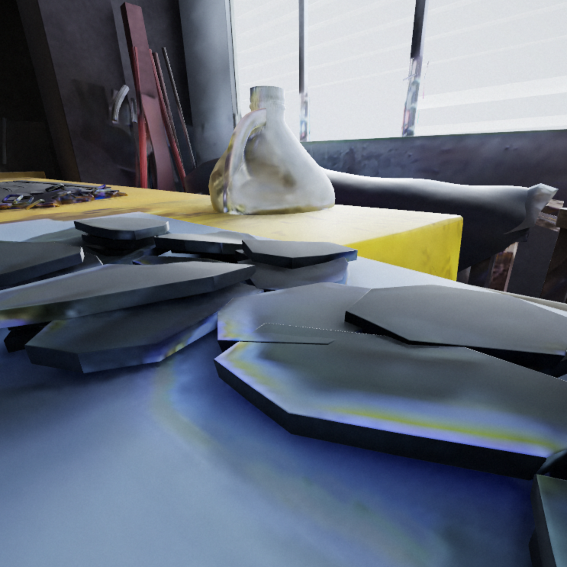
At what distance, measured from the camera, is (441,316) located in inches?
3.21

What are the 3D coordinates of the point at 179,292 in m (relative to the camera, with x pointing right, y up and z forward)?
(-0.032, -0.003, 0.097)

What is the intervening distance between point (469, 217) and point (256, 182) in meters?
0.685

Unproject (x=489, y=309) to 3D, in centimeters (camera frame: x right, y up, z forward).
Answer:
(5.7, -0.7, 8.8)

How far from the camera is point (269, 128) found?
36.7 centimetres

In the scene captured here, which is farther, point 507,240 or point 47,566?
point 507,240

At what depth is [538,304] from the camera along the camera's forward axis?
136mm

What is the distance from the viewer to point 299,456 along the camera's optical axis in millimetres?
52

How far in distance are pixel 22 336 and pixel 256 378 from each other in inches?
3.14

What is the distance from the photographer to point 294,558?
0.124 ft

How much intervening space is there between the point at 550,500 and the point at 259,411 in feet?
0.143

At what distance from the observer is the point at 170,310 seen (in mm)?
96

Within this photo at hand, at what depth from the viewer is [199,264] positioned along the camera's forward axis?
5.28 inches

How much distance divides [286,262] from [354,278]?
1.46 inches

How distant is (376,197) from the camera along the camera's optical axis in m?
0.989

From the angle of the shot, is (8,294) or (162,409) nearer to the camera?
(162,409)

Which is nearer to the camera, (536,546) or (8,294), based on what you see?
(536,546)
